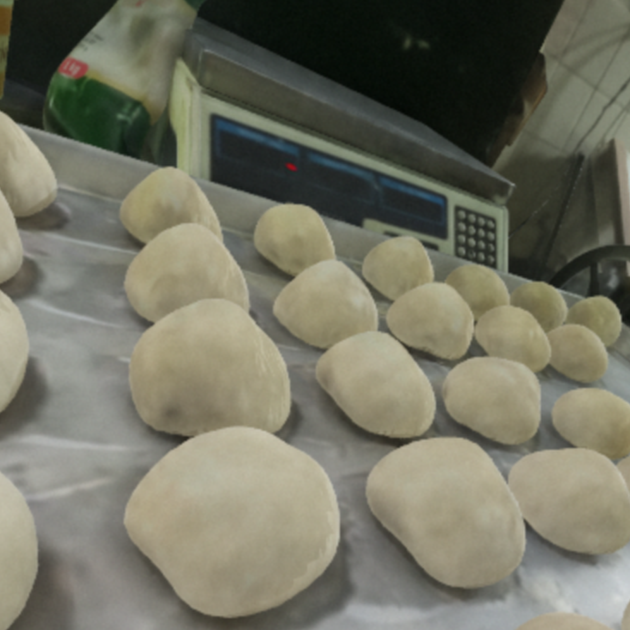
**Question:** Is the spot at <47, 107> nearer than 30 cm to the camera or not?
**Answer:** Nope

**Question:** How far apart, point to point, are the spot at <143, 31> and the spot at <416, 486>? Tell me briefly.
**Answer:** 48.6 cm

**Question:** Range to the spot at <143, 31>? Answer in a sentence.
**Answer:** Its depth is about 52.5 cm.

**Question:** Measured from the camera, is the spot at <248, 402> farther than the spot at <416, 486>?
**Answer:** Yep

**Question:** Camera distance of the spot at <411, 493>? Answer in a sentence.
**Answer:** That's 17.7 cm.

**Question:** How far into the scene is the spot at <606, 335>, counting from the camera? Tell me briefly.
**Answer:** Approximately 52.0 cm.

**Question:** how far away is the spot at <411, 400> from the camera in this shot
Tell me briefly.
**Answer:** 24.1 cm or so.

